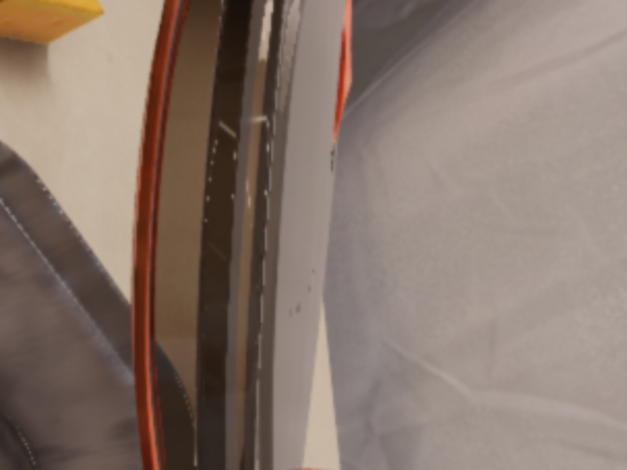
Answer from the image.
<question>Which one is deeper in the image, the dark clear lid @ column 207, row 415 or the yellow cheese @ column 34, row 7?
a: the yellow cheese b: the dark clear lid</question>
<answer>a</answer>
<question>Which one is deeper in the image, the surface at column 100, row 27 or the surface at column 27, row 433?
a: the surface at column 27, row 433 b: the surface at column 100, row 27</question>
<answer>b</answer>
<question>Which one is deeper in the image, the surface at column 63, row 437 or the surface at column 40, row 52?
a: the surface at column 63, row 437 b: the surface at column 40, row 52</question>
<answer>b</answer>
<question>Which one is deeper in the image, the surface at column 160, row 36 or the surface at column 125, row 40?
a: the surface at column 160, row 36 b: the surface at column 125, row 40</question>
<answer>b</answer>
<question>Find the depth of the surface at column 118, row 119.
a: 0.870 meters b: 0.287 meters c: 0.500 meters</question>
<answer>c</answer>
